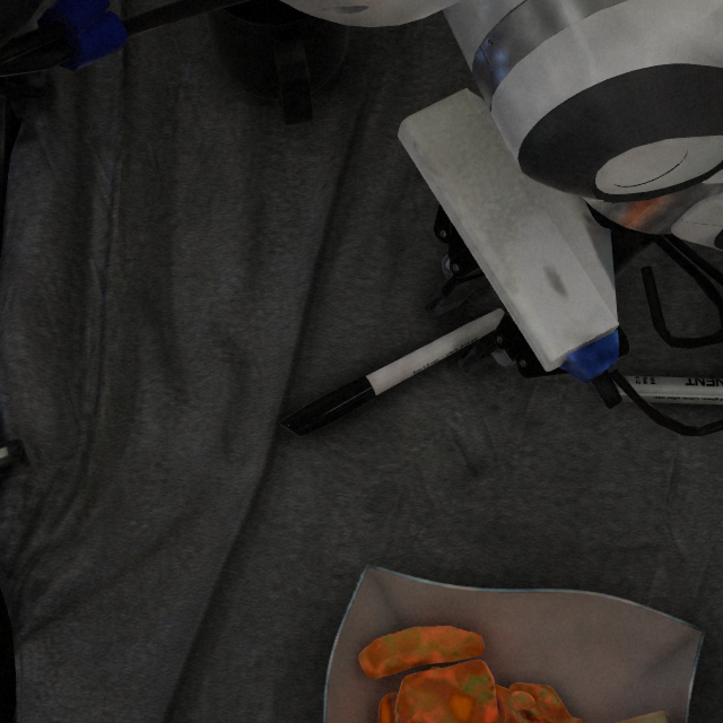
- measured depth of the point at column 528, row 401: 106.5 centimetres.
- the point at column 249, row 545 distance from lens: 104.4 centimetres.
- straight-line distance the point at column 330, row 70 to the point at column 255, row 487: 24.0 centimetres.
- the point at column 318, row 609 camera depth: 103.3 centimetres.
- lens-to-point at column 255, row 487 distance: 104.8 centimetres.
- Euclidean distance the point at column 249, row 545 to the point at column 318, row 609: 5.1 centimetres.
